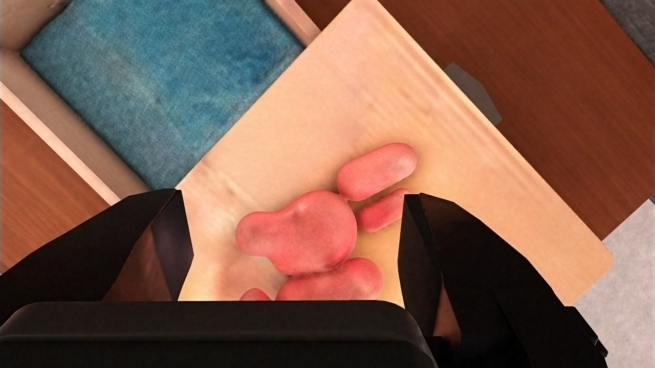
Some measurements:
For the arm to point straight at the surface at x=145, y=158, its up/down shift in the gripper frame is 2.0 cm down.
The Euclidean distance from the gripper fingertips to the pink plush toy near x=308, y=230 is 3.0 cm.
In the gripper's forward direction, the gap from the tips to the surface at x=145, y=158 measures 9.7 cm.
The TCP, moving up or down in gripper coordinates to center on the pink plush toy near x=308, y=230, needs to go 1.5 cm down.
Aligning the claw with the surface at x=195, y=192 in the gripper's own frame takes 4.4 cm left and 1.7 cm down.
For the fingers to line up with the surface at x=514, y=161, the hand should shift 8.3 cm right.
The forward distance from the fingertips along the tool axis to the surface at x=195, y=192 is 5.6 cm.
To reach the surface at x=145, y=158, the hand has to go left.
